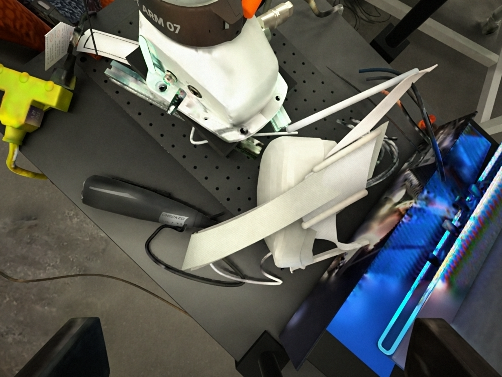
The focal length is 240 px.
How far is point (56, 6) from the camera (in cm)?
51.1
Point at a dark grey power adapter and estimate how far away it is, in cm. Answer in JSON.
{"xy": [144, 199], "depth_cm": 34.3}
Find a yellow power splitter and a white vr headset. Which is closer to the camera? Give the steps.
Yellow power splitter: pixel (30, 93), depth ≈ 34.4 cm
White vr headset: pixel (291, 189), depth ≈ 29.6 cm
Compare the depths: 29.6 < 34.4
Closer: white vr headset
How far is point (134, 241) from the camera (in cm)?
37.5
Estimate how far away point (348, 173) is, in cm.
31.6
